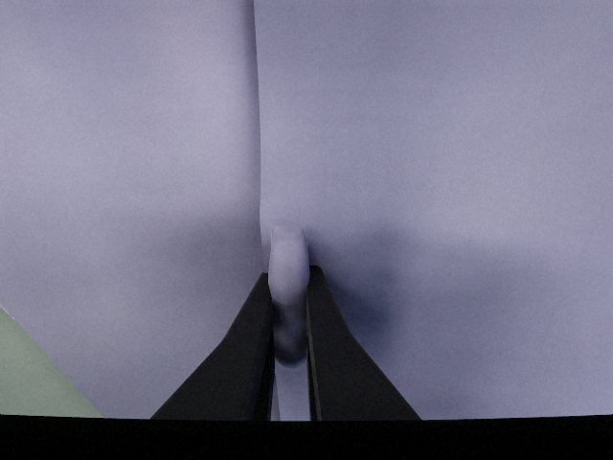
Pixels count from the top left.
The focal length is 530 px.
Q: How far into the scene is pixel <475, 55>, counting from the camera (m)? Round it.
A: Roughly 0.10 metres from the viewpoint.
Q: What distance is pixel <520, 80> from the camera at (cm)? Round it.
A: Its depth is about 10 centimetres.
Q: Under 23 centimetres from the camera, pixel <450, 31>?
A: Yep
